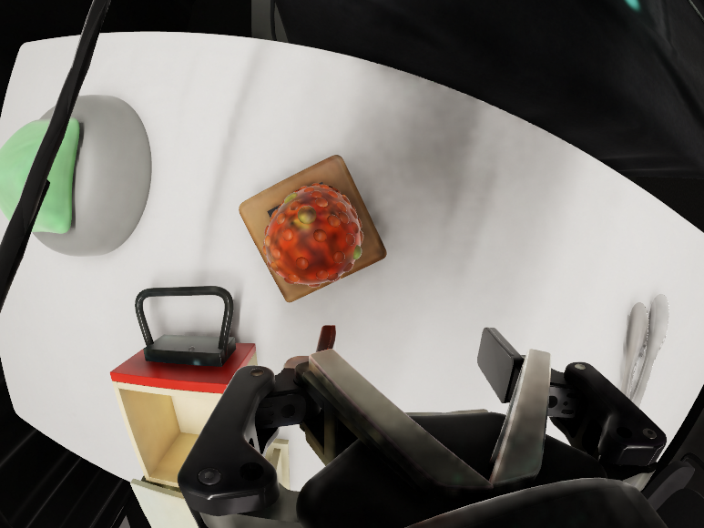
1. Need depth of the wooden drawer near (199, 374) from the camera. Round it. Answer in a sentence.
It's roughly 9 inches from the lens.
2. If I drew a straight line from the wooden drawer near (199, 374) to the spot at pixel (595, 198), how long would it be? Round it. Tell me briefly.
Best guess: 16 inches.
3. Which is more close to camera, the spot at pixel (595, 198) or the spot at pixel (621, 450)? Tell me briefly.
Should be the spot at pixel (621, 450).
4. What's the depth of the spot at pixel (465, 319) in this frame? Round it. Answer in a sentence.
It's 12 inches away.
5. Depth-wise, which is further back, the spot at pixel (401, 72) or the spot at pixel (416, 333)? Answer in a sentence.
The spot at pixel (416, 333) is further.
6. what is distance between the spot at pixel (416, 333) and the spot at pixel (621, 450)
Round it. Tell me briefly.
Best guess: 10 inches.
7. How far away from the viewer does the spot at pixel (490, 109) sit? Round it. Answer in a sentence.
It's roughly 10 inches from the lens.
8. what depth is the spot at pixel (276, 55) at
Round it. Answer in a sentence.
It's about 10 inches away.
